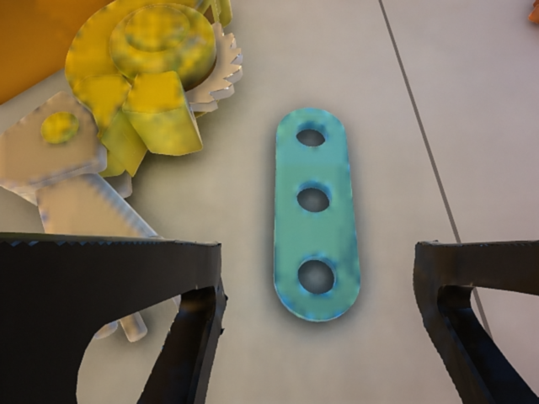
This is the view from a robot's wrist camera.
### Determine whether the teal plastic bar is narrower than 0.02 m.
no

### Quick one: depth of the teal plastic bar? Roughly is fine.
0.14 m

